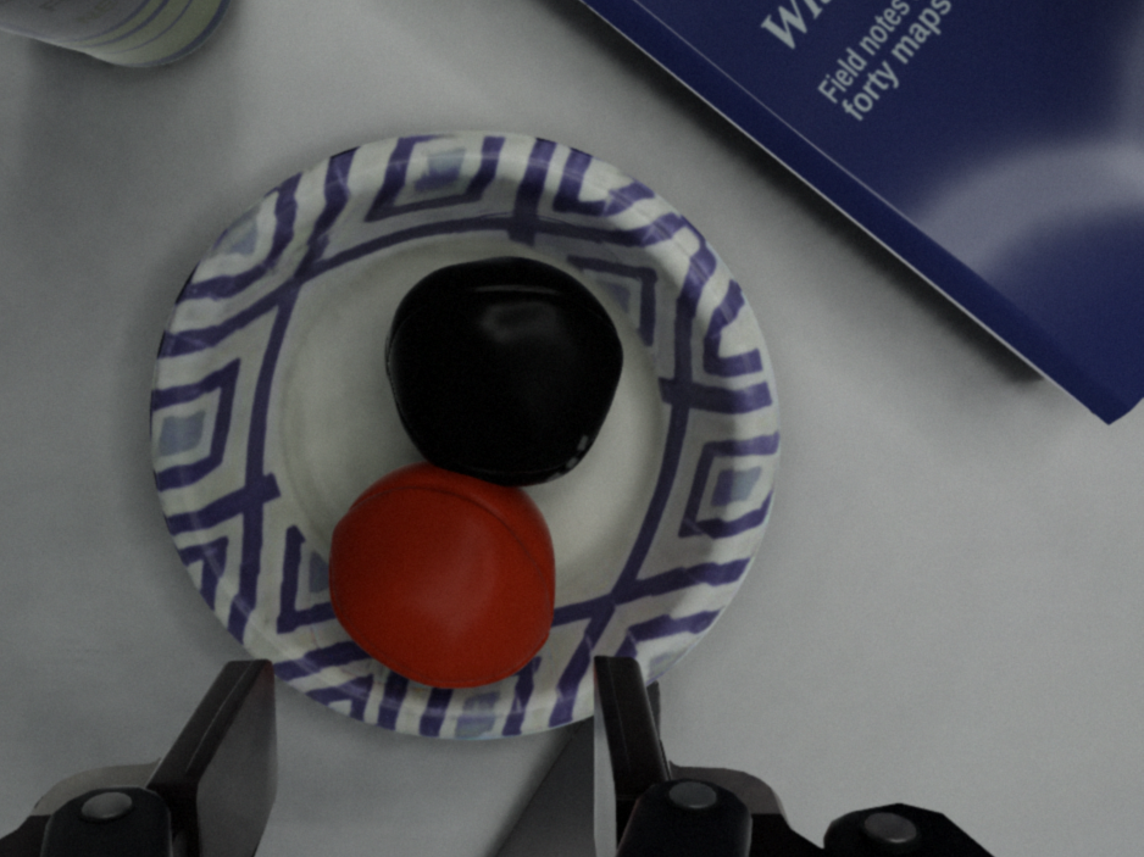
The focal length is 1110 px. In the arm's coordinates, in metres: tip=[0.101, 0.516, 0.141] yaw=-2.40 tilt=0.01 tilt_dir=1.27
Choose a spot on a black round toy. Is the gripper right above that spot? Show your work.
Black round toy: pixel (505, 377)
Spot straight below the gripper: (469, 524)
Gap right in the image ≈ 0.008 m
Gap up in the image ≈ 0.034 m
Image right, in the arm's axes = (cos(yaw), sin(yaw)) = (cos(-2.40), sin(-2.40)) = (-0.737, -0.675)
Image up, in the arm's axes = (-sin(yaw), cos(yaw)) = (0.675, -0.737)
Move = gap right × image right + gap up × image up = 0.008 × (-0.737, -0.675) + 0.034 × (0.675, -0.737) = (0.017, -0.030) m
New position = tip + move = (0.101, 0.516) + (0.017, -0.030) = (0.118, 0.486) m
Length of the move = √(0.017² + (-0.030)²) = 0.034 m
Lined up (within 0.02 m)? 0.034 ≥ 0.02, so no
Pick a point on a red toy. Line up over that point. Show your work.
Red toy: pixel (420, 565)
Spot straight below the gripper: (469, 524)
Gap right in the image ≈ -0.011 m
Gap up in the image ≈ -0.009 m
Image right, in the arm's axes = (cos(yaw), sin(yaw)) = (cos(-2.40), sin(-2.40)) = (-0.737, -0.675)
Image up, in the arm's axes = (-sin(yaw), cos(yaw)) = (0.675, -0.737)
Move = gap right × image right + gap up × image up = -0.011 × (-0.737, -0.675) + (-0.009) × (0.675, -0.737) = (0.002, 0.014) m
New position = tip + move = (0.101, 0.516) + (0.002, 0.014) = (0.103, 0.530) m
Length of the move = √(0.002² + 0.014²) = 0.014 m
Lined up already (within 0.02 m)? 0.014 < 0.02, so yes
